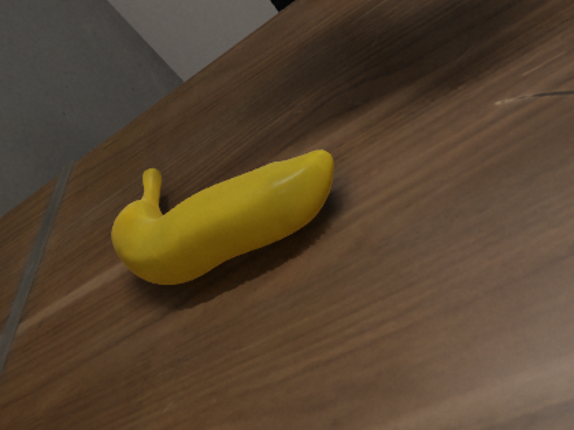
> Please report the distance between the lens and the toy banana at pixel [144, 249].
11.8 inches.
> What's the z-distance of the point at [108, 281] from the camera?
14.9 inches.
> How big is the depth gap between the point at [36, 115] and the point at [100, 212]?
18.8 inches.
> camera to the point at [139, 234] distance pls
12.3 inches.
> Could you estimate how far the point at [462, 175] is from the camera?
9.7 inches.
